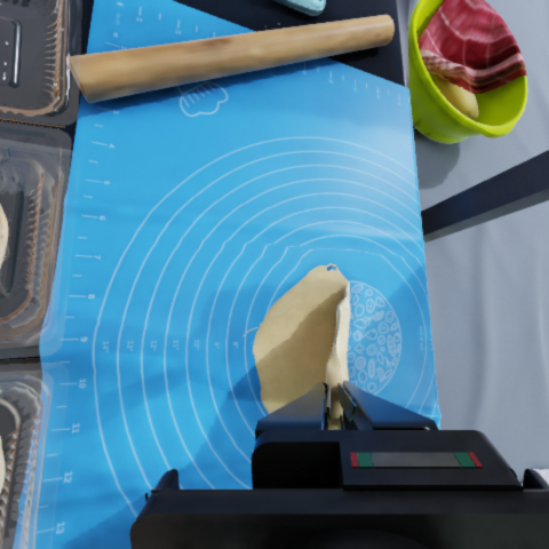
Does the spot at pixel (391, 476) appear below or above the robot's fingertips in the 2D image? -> below
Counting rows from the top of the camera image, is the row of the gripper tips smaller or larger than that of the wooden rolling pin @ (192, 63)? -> larger
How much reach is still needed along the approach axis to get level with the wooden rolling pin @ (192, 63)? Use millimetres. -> 82mm
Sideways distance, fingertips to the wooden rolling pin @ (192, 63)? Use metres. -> left by 0.096m
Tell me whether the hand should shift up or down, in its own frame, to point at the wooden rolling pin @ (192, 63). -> up
